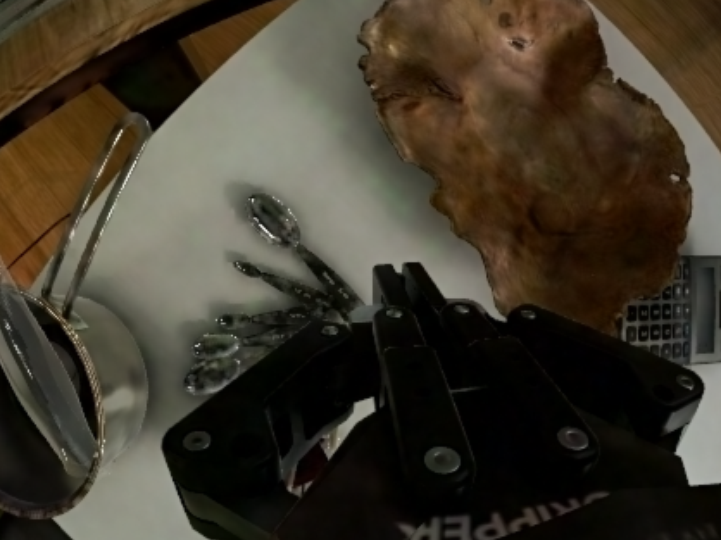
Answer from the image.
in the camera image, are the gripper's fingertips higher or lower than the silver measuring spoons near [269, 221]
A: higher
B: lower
B
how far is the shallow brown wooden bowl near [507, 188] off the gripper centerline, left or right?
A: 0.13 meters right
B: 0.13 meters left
A
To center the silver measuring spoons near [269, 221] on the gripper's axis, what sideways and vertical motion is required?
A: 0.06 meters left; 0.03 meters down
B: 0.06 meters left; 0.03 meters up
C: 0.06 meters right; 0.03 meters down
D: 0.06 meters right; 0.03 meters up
A
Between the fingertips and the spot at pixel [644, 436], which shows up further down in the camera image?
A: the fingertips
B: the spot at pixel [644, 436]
B
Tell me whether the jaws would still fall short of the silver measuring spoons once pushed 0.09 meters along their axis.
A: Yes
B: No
A
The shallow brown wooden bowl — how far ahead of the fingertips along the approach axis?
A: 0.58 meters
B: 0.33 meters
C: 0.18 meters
C
